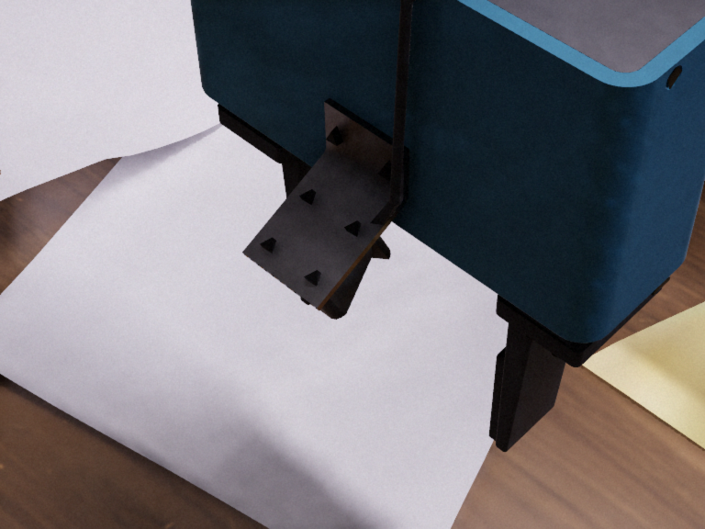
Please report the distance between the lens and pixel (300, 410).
~0.533 m

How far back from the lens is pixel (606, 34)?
~0.283 m

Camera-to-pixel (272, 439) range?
~0.525 m

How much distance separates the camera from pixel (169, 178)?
~0.614 m

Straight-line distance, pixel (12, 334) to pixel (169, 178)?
~0.104 m

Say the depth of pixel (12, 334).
~0.555 m

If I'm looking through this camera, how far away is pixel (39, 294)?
~0.570 m

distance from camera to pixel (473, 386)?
~0.535 m

